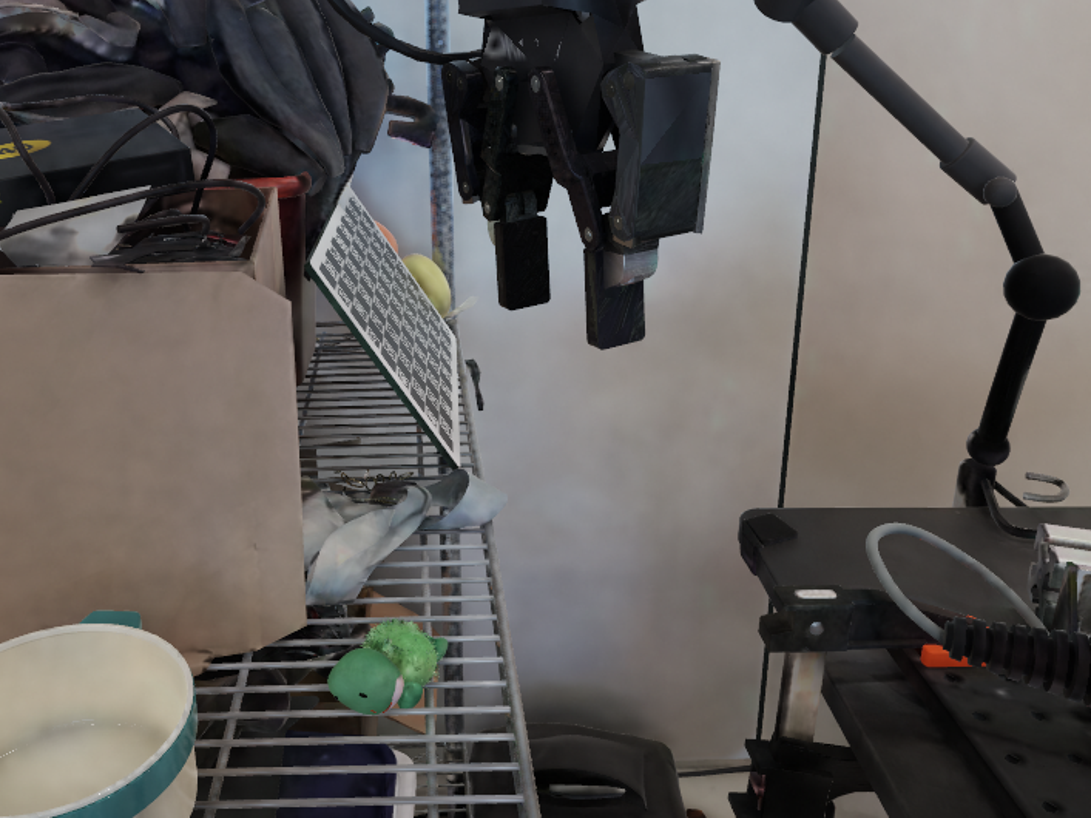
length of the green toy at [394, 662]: 2.3 inches
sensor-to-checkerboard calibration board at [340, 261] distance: 31.5 inches
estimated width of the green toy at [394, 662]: 1.6 inches
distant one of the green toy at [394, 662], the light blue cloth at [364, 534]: the light blue cloth
